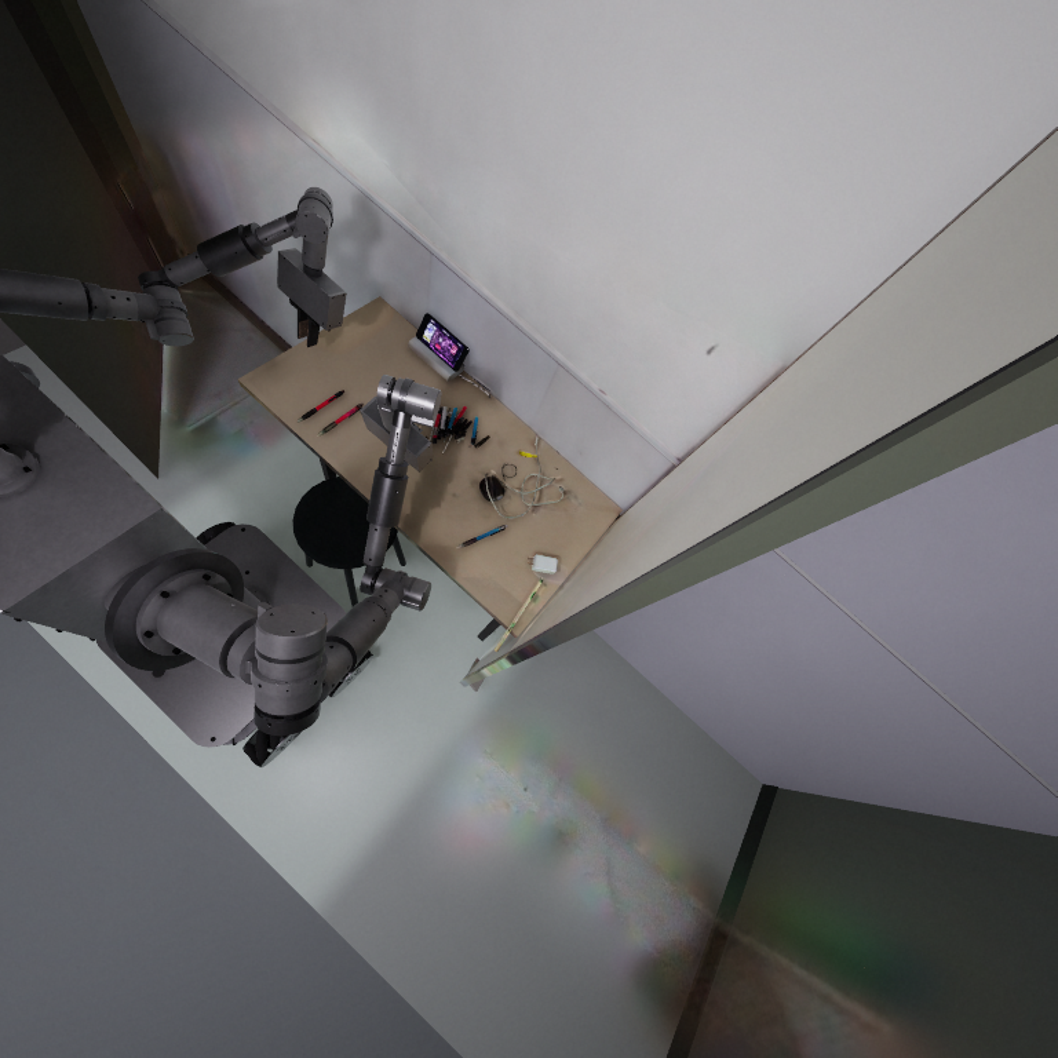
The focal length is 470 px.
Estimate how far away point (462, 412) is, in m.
1.25
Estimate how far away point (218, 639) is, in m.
0.56
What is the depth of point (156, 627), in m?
0.59
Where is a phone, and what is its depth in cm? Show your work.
Location: (430, 325)
Edge pixels: (420, 323), (464, 361)
Span in pixels = √((464 − 420)² + (361 − 323)²) = 58 px
True span ≈ 15.6 cm
Depth = focal length × true span / span in pixels = 470 × 15.6 / 58 = 126.4 cm
